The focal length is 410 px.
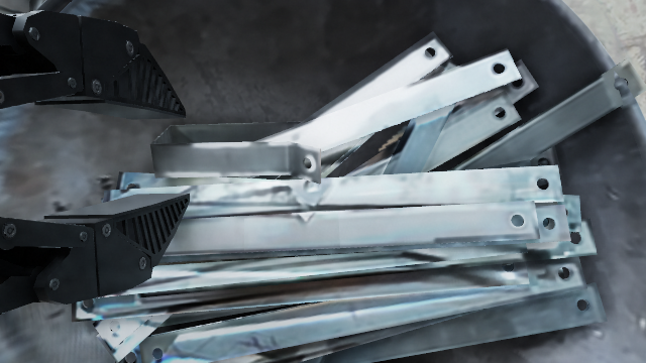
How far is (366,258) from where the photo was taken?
0.204 m

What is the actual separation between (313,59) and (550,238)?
0.561 feet

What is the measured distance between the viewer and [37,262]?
0.113 meters

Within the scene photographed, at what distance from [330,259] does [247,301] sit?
0.161 ft

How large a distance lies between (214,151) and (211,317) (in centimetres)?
8.9

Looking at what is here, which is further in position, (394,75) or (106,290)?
(394,75)

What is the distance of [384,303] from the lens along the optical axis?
0.688 feet

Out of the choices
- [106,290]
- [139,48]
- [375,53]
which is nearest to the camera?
[106,290]

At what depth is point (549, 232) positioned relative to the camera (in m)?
0.195

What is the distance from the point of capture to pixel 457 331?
211 mm

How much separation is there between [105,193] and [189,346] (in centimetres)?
9.4

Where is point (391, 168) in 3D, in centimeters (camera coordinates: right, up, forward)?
(3.8, 0.7, 22.4)

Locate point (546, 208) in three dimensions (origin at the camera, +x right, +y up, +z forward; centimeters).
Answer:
(10.9, -1.3, 19.8)

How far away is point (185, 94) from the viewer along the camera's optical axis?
0.832 feet

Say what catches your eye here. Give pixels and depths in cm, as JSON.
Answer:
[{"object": "bent silver strip", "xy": [237, 147], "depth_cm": 21.2}, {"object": "loose strip", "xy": [586, 244], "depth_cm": 20.2}, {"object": "silver metal strip", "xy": [557, 235], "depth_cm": 19.5}]

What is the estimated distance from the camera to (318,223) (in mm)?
203

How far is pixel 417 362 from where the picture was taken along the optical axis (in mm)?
249

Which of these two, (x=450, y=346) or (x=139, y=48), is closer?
(x=139, y=48)
